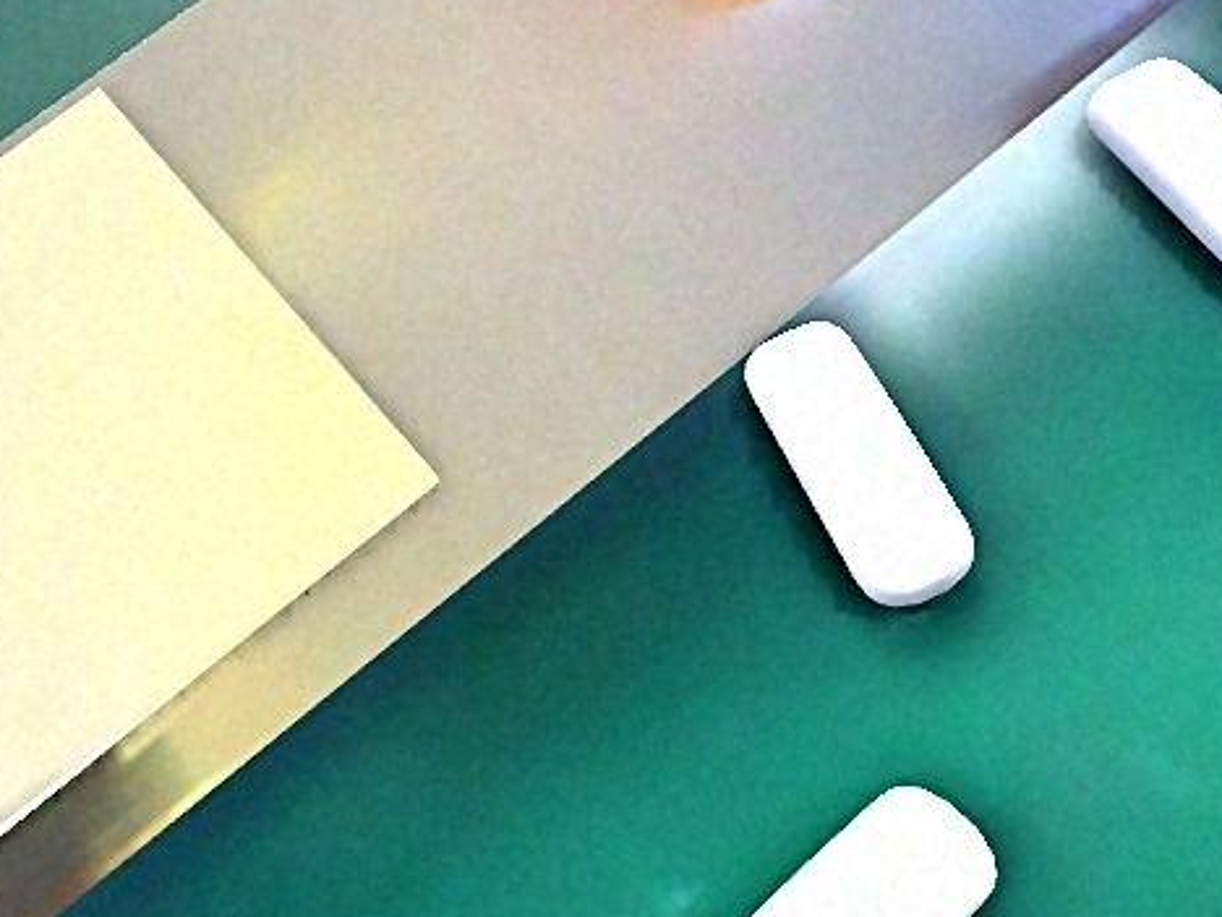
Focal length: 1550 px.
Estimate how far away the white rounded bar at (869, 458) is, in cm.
45.7
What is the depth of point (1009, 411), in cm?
48.4
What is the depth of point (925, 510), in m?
0.45
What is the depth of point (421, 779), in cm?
46.9
